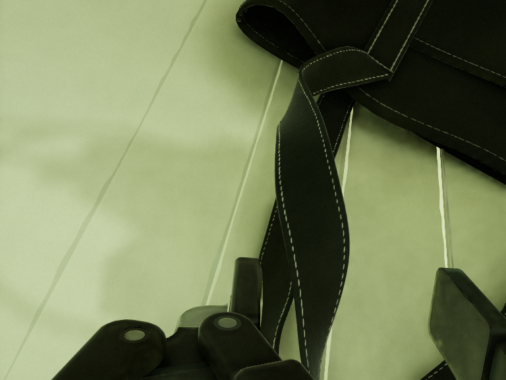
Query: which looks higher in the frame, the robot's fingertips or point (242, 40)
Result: point (242, 40)
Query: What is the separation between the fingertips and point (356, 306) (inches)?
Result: 7.6 in
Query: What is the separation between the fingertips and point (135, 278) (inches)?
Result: 7.2 in
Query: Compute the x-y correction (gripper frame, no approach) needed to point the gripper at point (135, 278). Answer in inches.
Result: 3.7 in to the left, 2.4 in down
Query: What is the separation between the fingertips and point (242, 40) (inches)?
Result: 15.5 in
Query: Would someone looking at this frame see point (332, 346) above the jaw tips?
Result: no
